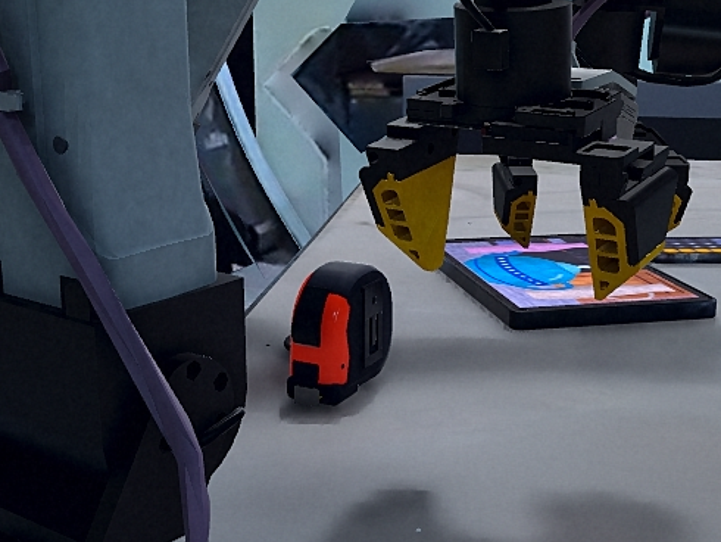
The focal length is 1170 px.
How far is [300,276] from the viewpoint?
3.395 feet

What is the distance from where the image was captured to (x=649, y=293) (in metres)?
0.923

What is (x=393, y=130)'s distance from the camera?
61.2 centimetres

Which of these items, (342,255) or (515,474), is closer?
(515,474)

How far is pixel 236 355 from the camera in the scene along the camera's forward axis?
0.390 m

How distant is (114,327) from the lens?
0.331 m

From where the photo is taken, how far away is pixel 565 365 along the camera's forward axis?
0.795 m

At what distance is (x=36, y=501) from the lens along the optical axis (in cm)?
37.9

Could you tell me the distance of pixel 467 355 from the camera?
81.6 centimetres

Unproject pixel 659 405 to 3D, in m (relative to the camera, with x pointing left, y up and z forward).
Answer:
(-0.184, -0.083, 0.721)

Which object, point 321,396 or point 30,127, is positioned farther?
point 321,396

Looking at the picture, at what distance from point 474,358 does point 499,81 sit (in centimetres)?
30.2

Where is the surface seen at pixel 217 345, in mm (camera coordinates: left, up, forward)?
(46, -24, 382)

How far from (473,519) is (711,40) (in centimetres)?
46.0

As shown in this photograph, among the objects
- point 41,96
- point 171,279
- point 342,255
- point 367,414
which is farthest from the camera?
point 342,255

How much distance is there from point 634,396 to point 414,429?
152mm

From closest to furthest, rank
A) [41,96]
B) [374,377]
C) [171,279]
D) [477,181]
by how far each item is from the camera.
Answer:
[41,96] < [171,279] < [374,377] < [477,181]

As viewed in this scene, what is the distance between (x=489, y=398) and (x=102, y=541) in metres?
0.416

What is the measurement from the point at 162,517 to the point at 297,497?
9.16 inches

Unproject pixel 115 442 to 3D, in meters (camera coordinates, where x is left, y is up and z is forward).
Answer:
(0.073, -0.051, 0.354)

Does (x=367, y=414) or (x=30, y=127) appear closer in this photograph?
(x=30, y=127)

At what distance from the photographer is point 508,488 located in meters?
0.603

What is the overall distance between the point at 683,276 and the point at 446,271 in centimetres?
21.3
